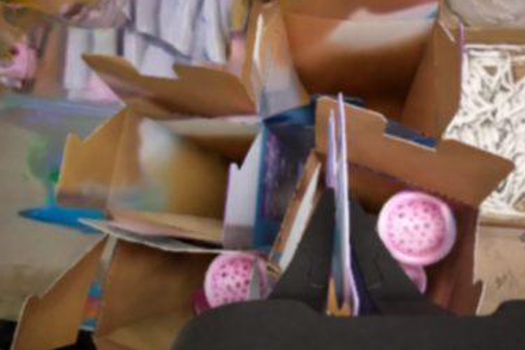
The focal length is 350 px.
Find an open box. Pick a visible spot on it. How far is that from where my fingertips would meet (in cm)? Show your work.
Where the fingertips would meet: pixel (334, 195), depth ~ 14.6 cm
Open box: pixel (186, 169), depth ~ 37.8 cm
Forward = object depth - fingertip depth = 37.8 - 14.6 = 23.2 cm
Right of the fingertips ~ -14.5 cm
Down from the fingertips ~ -1.2 cm
Distance = sqrt(forward**2 + right**2 + down**2) = sqrt(23.2**2 + (-14.5)**2 + (-1.2)**2) = 27.4 cm
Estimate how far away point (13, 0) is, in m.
0.829
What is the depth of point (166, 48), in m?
0.767
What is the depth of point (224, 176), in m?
0.483
